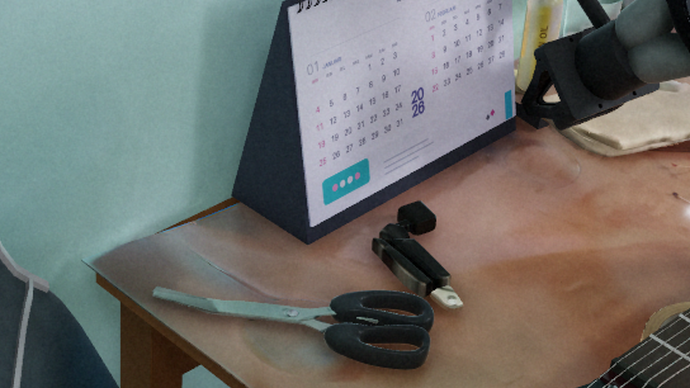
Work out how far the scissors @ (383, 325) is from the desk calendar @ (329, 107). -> 16.6 centimetres
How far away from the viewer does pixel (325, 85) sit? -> 103.6 centimetres
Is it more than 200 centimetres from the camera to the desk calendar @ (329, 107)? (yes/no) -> No
